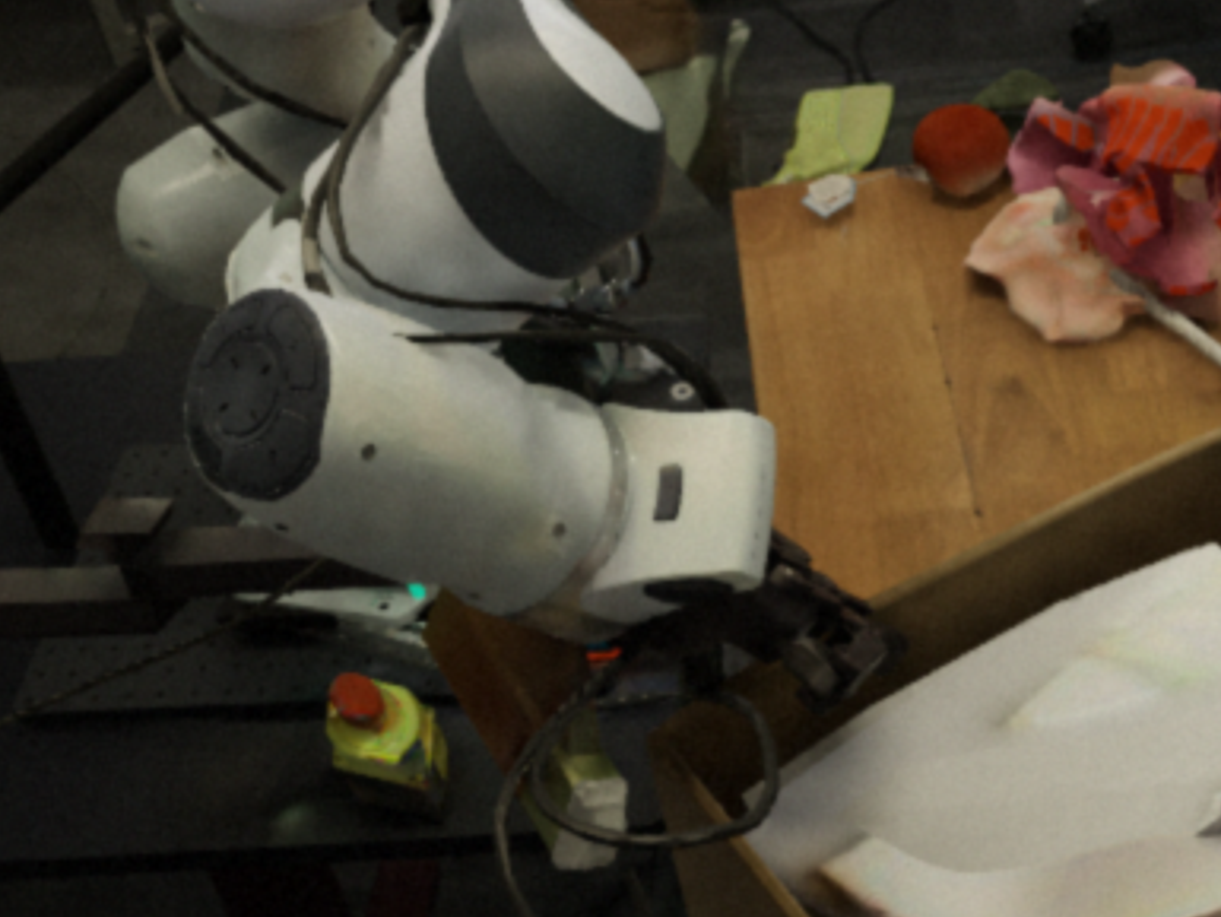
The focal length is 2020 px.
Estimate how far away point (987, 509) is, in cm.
140.3
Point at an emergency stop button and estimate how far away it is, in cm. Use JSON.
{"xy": [375, 766], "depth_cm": 136.2}
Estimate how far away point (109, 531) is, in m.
1.019
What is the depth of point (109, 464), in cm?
175.2
